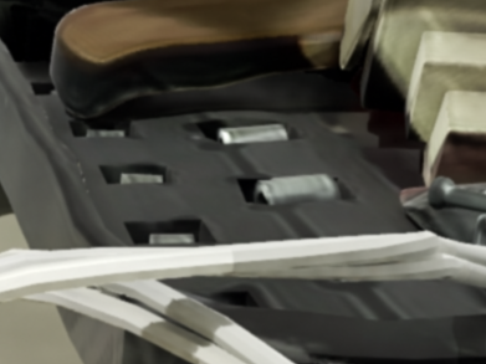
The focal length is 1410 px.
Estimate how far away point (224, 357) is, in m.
0.14
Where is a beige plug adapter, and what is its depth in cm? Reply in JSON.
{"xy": [434, 25], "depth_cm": 30.6}
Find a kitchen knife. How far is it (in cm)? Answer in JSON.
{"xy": [87, 47], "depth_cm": 32.7}
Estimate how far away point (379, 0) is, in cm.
31.0
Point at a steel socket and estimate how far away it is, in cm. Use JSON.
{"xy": [322, 188], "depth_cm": 28.7}
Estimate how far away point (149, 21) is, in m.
0.34
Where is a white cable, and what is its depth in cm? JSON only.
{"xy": [408, 257], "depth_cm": 14.4}
